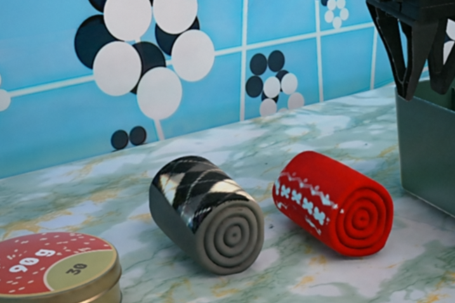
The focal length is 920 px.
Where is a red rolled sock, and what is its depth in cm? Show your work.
Location: (341, 224)
Endpoints: (315, 236), (355, 170)
Span in the image = √((355 − 315)² + (236 − 170)²) = 77 px
Real span ≈ 5.4 cm
Distance = focal length × real span / span in the image = 920 × 5.4 / 77 = 64.5 cm
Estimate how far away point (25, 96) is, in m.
0.878
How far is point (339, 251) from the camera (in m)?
0.630
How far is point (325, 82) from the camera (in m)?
1.109
